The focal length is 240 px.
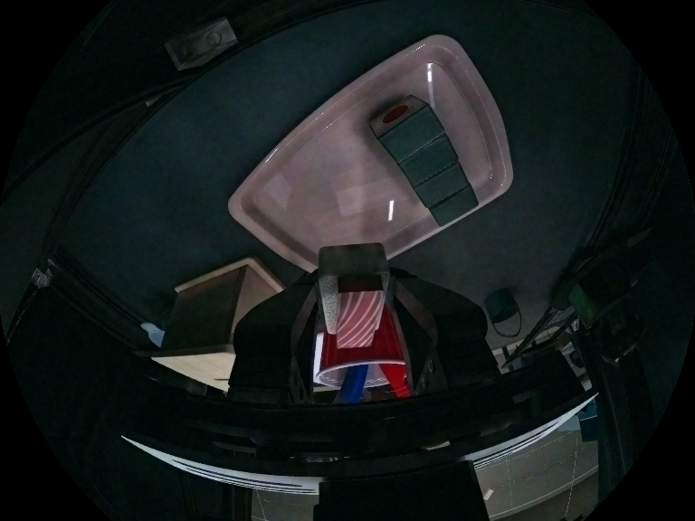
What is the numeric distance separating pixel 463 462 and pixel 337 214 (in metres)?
0.197

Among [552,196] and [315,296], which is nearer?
[315,296]

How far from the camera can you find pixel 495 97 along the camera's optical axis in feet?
0.428

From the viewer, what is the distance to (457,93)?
0.131 m

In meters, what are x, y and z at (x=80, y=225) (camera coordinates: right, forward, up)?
(-0.353, 0.177, 0.046)

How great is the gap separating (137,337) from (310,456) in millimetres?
652

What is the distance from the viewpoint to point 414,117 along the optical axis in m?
0.115

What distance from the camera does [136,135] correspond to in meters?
0.128

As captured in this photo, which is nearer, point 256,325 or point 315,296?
point 256,325

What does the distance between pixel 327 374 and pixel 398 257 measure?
0.495ft

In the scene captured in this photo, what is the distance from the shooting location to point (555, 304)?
343 millimetres

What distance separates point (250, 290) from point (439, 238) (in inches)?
7.93

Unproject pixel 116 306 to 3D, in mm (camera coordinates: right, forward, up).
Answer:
(-451, 313, -89)

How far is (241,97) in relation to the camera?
128mm

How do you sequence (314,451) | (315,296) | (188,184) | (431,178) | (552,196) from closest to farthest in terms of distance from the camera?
(314,451) < (315,296) < (431,178) < (188,184) < (552,196)

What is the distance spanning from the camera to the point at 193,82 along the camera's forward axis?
0.362ft

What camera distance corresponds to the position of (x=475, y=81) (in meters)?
0.115
